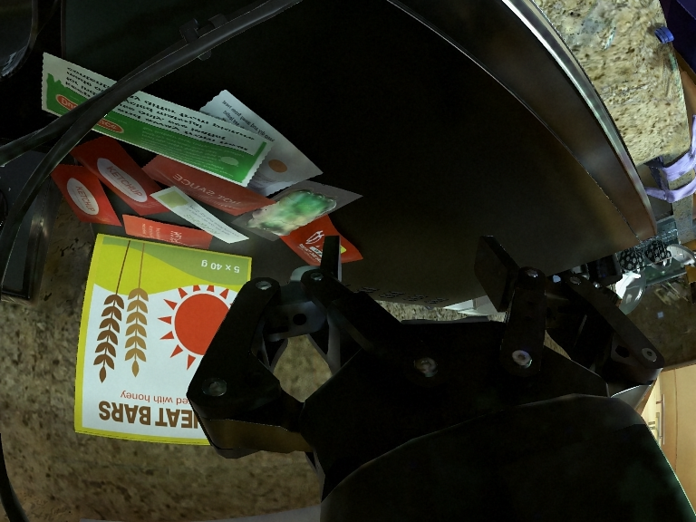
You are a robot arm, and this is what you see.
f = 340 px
For the fingertips to be even with the white sachet at [173, 196], the arm must advance 0.6cm.
In the left-right direction, the red sachet at [170, 236] is displaced from the claw by 15.8cm to the left.
The straight-line distance between the gripper tips and the ketchup sachet at [90, 197] is 18.9cm.
With respect to the gripper tips, the lateral displacement of the white sachet at [173, 196] is 12.4cm to the left.
In the end effector frame, the vertical misalignment between the approach axis and the white sachet at [173, 196] is 2.8cm up.
The surface at [132, 237] lies ahead of the gripper tips, along the gripper axis, by 6.0cm.
